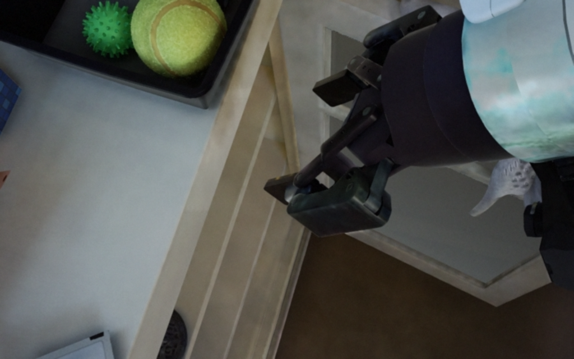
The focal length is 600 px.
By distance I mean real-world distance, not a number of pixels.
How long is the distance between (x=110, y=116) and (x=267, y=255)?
96.9 cm

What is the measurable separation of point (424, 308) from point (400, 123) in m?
1.214

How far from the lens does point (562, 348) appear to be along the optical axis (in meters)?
1.382

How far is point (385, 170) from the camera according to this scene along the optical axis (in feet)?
1.043

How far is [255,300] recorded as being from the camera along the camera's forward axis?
133.7 cm

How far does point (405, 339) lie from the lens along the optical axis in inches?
55.42

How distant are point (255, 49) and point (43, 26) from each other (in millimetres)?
161

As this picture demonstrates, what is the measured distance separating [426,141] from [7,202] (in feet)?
0.946

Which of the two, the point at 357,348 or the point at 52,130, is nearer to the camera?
the point at 52,130

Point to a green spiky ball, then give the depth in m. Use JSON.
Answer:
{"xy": [114, 21], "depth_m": 0.412}

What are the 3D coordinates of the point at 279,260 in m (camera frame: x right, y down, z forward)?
(-0.016, 0.185, 1.364)

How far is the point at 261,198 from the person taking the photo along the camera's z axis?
110.9cm

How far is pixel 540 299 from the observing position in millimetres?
1420

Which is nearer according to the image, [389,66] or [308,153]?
[389,66]

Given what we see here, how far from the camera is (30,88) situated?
440 mm

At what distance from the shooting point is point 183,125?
423 mm

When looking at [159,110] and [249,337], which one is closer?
[159,110]

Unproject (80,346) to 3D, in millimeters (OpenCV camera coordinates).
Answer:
(-126, 102, 366)
